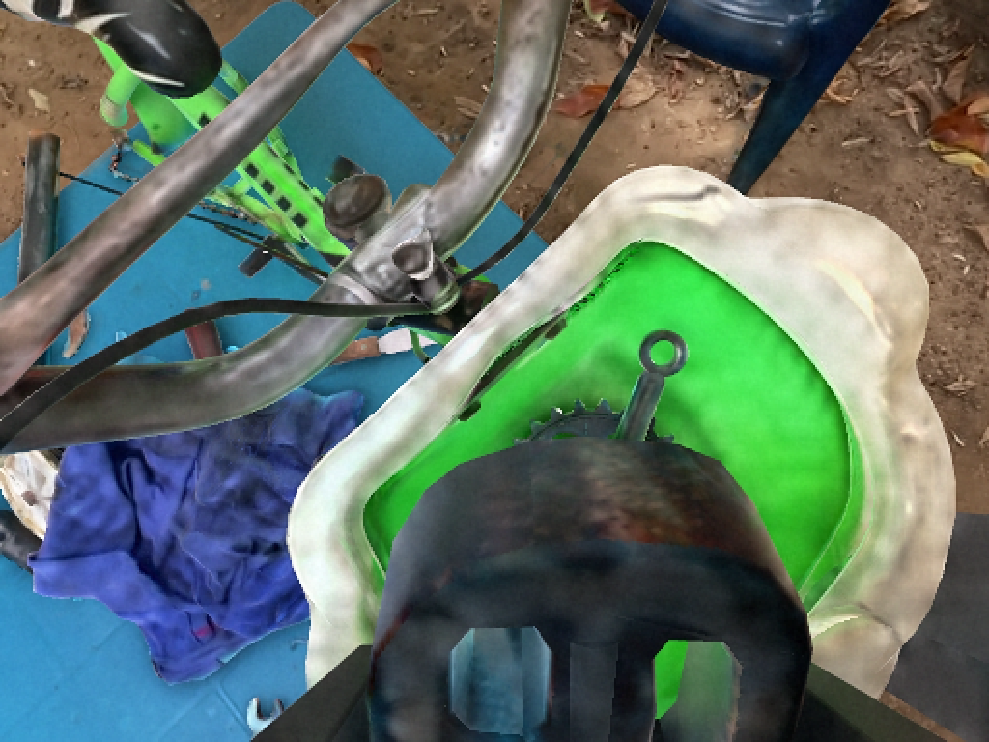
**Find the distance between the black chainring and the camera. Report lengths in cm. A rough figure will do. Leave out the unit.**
29

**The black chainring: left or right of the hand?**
right

